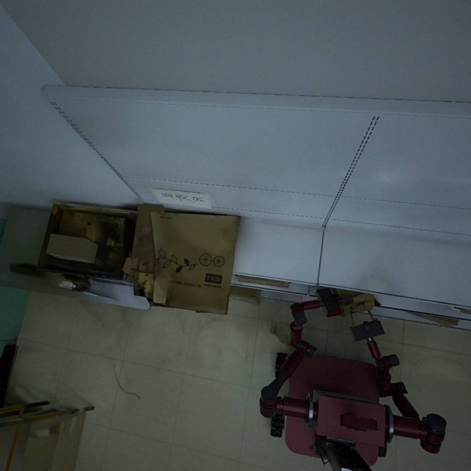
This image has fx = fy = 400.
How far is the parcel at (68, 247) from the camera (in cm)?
219.6
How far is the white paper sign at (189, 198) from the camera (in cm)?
194.8
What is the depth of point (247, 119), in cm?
109.7
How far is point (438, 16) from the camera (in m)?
0.709
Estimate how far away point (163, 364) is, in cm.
307.4
